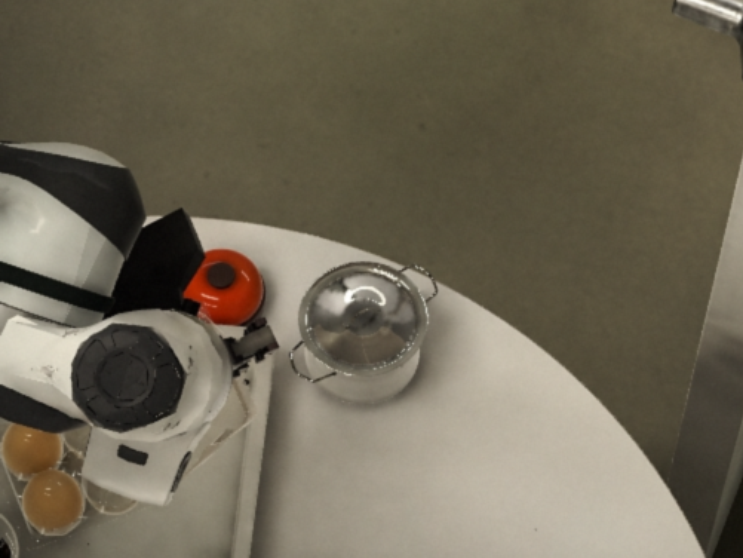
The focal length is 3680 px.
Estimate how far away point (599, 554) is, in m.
2.84
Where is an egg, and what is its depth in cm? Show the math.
Pixel: (58, 497)
Edge pixels: (22, 498), (82, 498)
Size in the image = 82 - 22 = 60 px
Real size ≈ 4.5 cm
Distance from the camera = focal length * real size / size in the image = 3680 * 4.5 / 60 = 276.0 cm
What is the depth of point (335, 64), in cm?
385.2
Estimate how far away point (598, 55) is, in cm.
388.0
